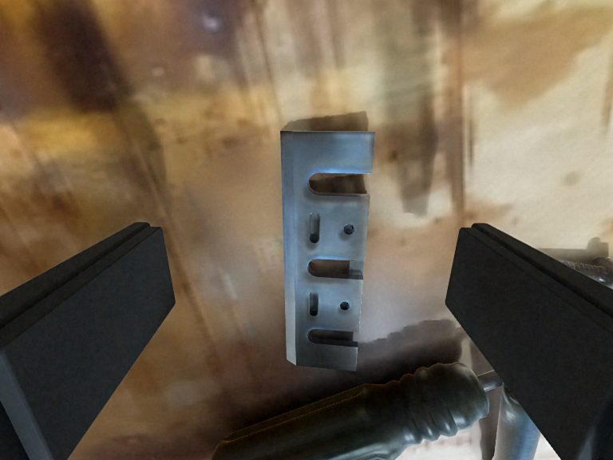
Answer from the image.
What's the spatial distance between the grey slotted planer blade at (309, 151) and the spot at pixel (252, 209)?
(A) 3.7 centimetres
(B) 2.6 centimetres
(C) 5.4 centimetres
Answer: (B) 2.6 centimetres
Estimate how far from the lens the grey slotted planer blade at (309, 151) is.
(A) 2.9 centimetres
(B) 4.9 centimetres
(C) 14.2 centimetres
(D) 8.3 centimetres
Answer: (D) 8.3 centimetres
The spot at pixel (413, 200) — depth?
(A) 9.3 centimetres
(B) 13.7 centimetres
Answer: (A) 9.3 centimetres
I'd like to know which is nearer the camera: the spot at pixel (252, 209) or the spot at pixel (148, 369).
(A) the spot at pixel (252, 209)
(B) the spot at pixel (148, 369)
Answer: (A) the spot at pixel (252, 209)
